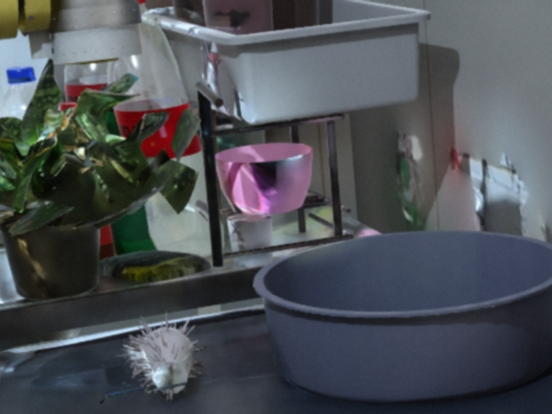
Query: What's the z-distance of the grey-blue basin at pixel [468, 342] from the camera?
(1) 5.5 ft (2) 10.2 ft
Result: 1
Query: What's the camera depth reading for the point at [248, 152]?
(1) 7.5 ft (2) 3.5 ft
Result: 1
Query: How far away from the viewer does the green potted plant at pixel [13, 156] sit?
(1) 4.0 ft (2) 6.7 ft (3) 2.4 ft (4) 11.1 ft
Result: 2
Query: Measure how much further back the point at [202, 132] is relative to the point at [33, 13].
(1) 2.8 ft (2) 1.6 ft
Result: 2
